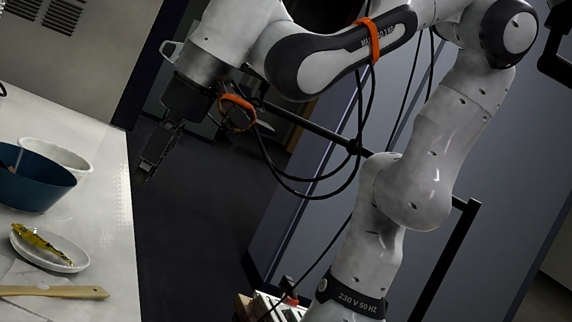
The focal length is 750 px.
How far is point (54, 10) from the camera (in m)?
2.160
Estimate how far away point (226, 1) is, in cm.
107.4
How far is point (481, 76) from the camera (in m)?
1.291
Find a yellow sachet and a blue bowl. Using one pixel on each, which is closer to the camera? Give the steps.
Yellow sachet: pixel (22, 229), depth: about 106.8 cm
Blue bowl: pixel (39, 193), depth: about 118.6 cm
Compare the depths: 106.8 < 118.6
Answer: yellow sachet
